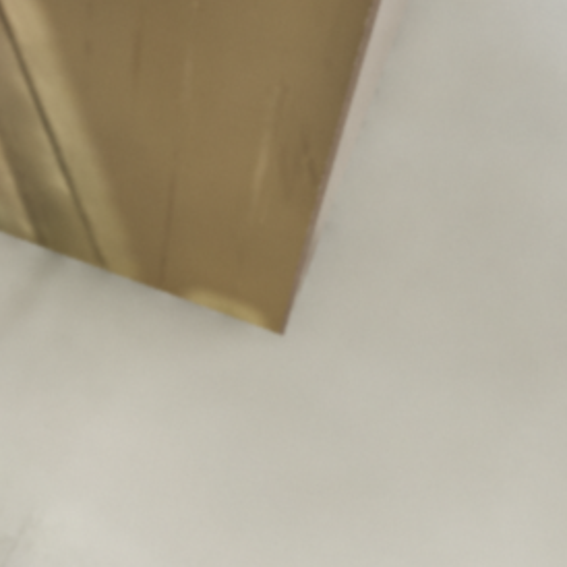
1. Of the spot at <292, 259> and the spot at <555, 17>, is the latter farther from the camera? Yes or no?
Yes.
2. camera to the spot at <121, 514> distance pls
89.9 cm.
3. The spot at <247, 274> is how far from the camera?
99.0 cm.
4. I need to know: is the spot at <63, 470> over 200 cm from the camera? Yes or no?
No.
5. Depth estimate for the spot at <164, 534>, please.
89.6 cm.
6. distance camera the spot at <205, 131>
86.8 cm.
